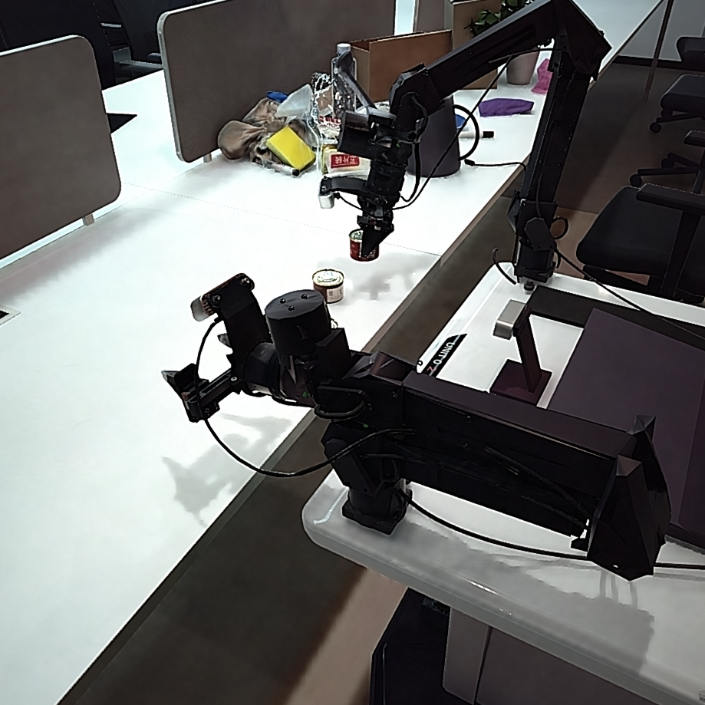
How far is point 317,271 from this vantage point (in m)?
1.105

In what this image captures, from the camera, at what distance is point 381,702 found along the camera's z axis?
118.5 centimetres

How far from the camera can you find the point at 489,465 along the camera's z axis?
59.1cm

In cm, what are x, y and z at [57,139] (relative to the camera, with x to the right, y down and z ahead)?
(-55.0, -39.7, 121.0)

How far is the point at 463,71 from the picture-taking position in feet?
3.107

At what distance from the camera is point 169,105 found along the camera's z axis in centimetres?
146.4

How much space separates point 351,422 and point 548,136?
603 millimetres

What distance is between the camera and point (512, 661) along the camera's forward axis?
3.431 ft

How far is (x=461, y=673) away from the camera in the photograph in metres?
1.107

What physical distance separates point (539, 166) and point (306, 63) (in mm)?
1105

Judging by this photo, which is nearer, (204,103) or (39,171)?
(39,171)

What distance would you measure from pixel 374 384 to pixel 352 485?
0.128 m

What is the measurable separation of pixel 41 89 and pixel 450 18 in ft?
4.534

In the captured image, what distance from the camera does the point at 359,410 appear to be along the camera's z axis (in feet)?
1.958

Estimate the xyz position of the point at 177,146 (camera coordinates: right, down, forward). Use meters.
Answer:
(-0.408, -0.479, 1.518)

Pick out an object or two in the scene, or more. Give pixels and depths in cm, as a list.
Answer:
- yellow sponge (291, 147): 156.1 cm

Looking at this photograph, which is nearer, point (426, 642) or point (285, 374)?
point (285, 374)

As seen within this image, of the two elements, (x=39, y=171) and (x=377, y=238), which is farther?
(x=39, y=171)
